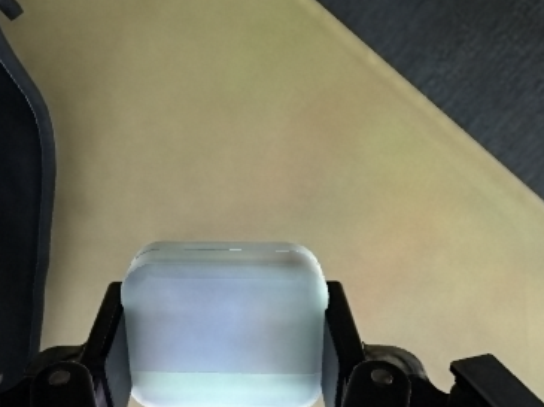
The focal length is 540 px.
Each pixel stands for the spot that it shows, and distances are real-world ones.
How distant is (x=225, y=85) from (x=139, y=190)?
0.143ft

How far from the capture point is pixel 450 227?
0.186 m

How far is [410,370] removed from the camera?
0.386 feet

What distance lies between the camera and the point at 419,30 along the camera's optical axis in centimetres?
84.6

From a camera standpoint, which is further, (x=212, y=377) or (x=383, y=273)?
(x=383, y=273)

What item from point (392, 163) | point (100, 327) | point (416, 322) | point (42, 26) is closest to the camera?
point (100, 327)

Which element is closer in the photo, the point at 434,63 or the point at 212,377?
the point at 212,377

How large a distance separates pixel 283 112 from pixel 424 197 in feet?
0.180

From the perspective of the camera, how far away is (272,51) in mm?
163

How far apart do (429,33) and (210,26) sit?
76.2 centimetres

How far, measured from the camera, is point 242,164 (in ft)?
0.568

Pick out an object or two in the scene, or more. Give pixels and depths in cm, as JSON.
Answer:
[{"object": "white earbud case", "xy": [225, 342], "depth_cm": 13.4}]

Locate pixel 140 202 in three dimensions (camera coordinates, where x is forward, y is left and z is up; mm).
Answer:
(174, 43, 0)

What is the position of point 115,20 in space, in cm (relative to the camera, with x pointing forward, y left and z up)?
(15.6, 4.5, 5.3)

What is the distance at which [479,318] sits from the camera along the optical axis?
0.651 feet

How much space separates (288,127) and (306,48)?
0.024 m

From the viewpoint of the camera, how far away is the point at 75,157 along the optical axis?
6.62 inches

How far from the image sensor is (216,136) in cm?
17.0
